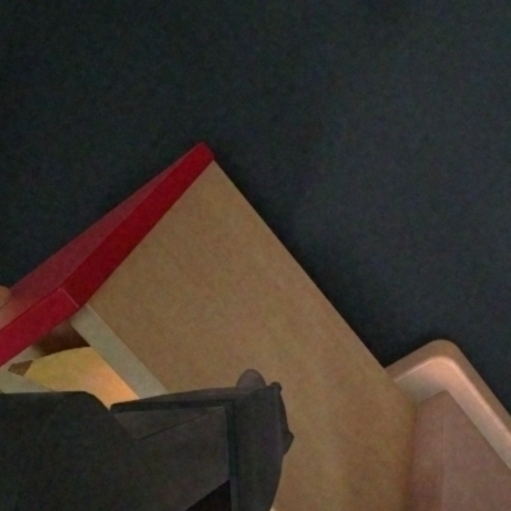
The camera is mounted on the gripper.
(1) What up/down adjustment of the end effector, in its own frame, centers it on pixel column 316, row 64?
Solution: 2.2 in up.
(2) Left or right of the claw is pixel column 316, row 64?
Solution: Left.
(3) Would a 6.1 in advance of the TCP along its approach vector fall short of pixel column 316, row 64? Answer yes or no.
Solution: No.
